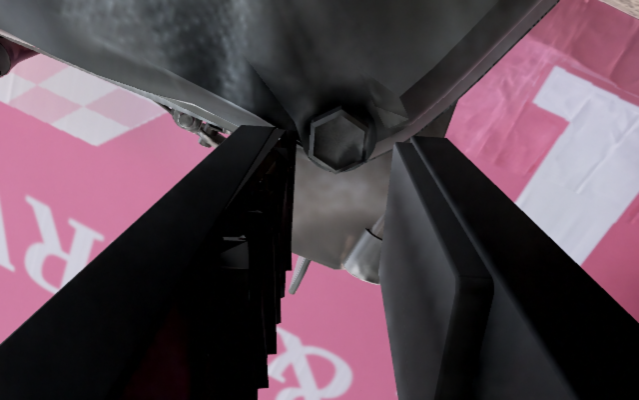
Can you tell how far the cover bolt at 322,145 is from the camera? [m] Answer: 0.08
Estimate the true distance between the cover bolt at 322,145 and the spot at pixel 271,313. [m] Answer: 0.04
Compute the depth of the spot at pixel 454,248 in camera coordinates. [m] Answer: 0.04
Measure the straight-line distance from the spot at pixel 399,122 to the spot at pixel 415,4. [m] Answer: 0.02
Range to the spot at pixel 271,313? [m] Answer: 0.06
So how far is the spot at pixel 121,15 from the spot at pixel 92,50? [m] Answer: 0.01
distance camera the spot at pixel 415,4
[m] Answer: 0.07
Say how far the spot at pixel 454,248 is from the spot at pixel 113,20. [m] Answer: 0.07
